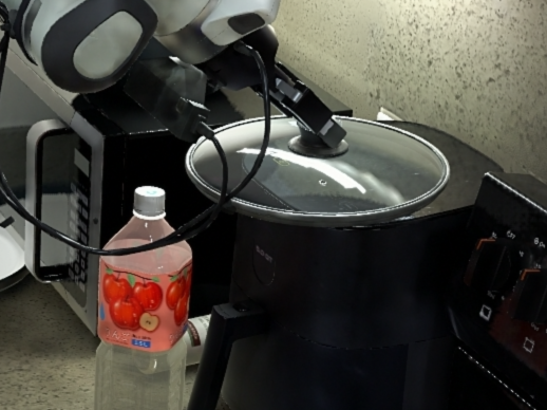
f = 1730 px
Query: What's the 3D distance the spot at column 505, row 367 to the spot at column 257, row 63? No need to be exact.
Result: approximately 0.4 m
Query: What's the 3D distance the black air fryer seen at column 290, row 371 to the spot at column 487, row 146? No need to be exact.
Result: approximately 0.3 m
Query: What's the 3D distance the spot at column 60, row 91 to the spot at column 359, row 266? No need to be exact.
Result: approximately 0.5 m
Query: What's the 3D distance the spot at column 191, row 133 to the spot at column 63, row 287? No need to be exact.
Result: approximately 0.6 m
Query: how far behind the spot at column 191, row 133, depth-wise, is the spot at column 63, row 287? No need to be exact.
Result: approximately 0.5 m
